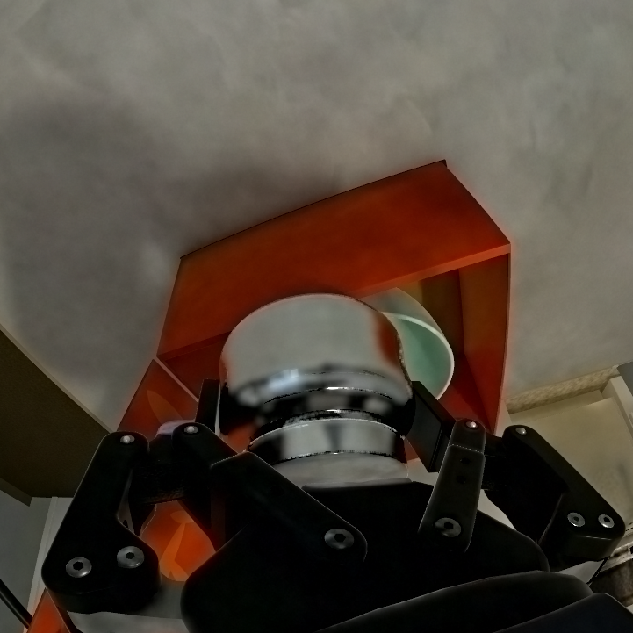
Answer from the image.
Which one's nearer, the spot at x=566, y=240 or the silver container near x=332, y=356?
the silver container near x=332, y=356
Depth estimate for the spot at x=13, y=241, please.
24.5 cm
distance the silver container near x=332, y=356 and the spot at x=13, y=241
27.7 cm
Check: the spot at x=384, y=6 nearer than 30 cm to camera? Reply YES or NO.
YES
